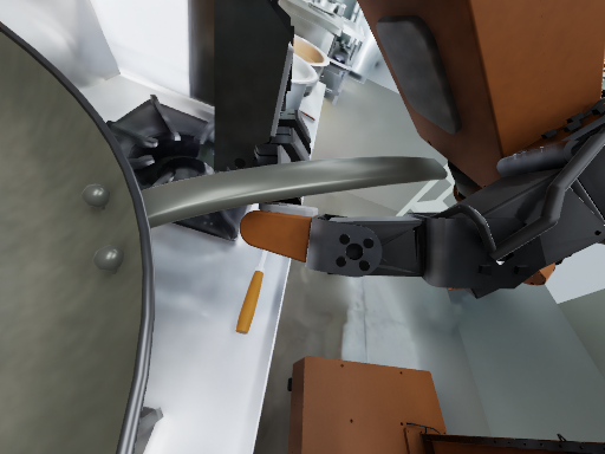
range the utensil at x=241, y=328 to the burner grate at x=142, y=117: 23 inches.
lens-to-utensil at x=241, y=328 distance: 14 inches.
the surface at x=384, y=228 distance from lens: 3 inches.
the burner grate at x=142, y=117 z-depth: 24 inches.
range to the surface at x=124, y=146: 21 inches.
